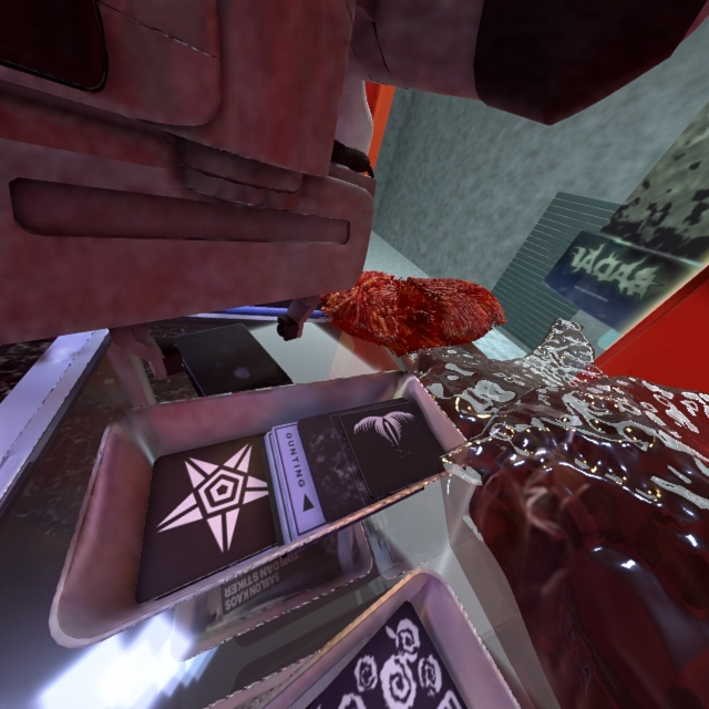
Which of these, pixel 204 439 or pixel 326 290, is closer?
pixel 204 439

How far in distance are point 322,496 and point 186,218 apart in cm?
14.8

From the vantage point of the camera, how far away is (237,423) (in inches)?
6.07

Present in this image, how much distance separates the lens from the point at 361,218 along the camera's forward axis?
16.3 centimetres

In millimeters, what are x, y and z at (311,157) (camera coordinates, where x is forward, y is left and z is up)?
(93, 17, 78)

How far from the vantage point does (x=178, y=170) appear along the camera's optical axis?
0.283 ft

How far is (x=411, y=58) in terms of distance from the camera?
0.111m

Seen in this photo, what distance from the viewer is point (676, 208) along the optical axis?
1.282ft

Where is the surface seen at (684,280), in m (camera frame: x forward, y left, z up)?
(0.385, -0.539, 0.121)

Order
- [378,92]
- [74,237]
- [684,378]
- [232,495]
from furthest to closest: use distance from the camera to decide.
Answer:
[378,92], [684,378], [232,495], [74,237]

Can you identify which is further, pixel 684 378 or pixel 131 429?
pixel 684 378

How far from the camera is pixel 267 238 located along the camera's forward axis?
0.128 metres

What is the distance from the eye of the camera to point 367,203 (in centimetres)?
15.9

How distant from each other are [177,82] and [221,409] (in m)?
0.138

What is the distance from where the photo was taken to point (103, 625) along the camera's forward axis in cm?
7.6

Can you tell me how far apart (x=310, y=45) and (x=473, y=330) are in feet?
0.966

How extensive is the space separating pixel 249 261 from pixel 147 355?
0.074m
